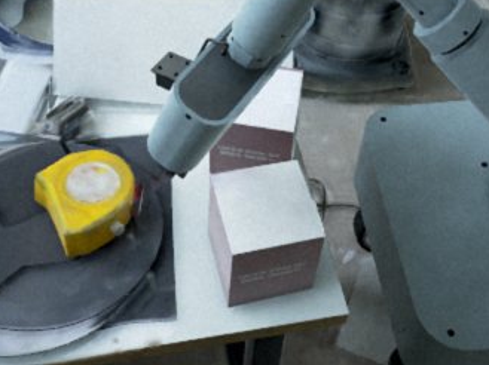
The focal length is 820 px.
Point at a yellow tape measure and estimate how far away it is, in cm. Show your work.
Location: (89, 218)
Endpoints: (68, 156), (114, 237)
Apparent span = √((114 - 68)² + (237 - 156)²) = 93 px
Actual span ≈ 9.1 cm
Depth = focal length × actual span / apparent span = 820 × 9.1 / 93 = 80.2 cm
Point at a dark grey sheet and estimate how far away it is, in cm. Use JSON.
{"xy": [15, 178], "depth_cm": 81.7}
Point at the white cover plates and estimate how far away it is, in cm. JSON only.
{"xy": [0, 112], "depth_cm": 87.7}
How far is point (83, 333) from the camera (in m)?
0.721
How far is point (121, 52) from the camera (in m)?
0.911
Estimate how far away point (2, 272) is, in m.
0.742
